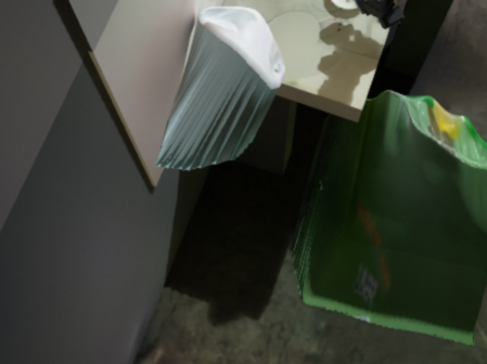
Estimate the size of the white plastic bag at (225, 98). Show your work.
True size ≈ 42.3 cm
Edges: (205, 166), (252, 8)
Size in pixels = sqrt((252 - 205)^2 + (166 - 8)^2) = 165 px
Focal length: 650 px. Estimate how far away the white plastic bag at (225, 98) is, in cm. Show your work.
Distance = focal length * true size / size in pixels = 650 * 42.3 / 165 = 166.6 cm
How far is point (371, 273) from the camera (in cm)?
221.6
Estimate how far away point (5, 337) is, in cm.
118.1
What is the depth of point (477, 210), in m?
1.946
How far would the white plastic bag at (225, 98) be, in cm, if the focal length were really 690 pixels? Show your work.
Distance = focal length * true size / size in pixels = 690 * 42.3 / 165 = 176.9 cm
